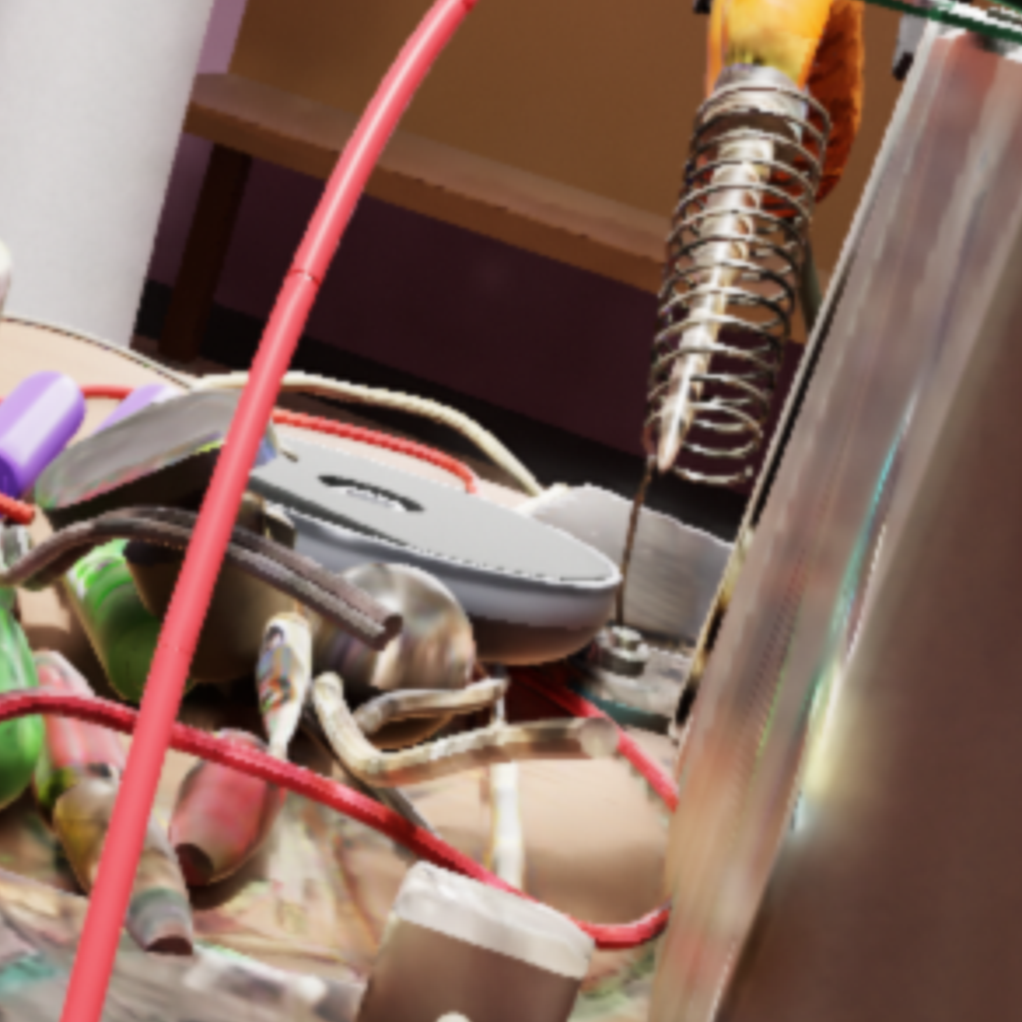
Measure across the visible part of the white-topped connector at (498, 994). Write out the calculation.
Actual size ≈ 2.4 cm
Endpoints: (378, 951), (566, 1019)
Size in the image = √((566 - 378)² + (1019 - 951)²) = 200 px
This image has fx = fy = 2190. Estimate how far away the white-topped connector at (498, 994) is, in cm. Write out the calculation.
Depth = focal length · actual size / size in the image = 2190 · 2.4 / 200 = 26.3 cm
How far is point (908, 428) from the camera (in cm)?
25.1
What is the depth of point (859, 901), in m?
0.239
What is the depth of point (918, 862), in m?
0.237
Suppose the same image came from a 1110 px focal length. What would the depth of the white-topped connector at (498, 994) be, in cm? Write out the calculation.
Depth = focal length · actual size / size in the image = 1110 · 2.4 / 200 = 13.3 cm
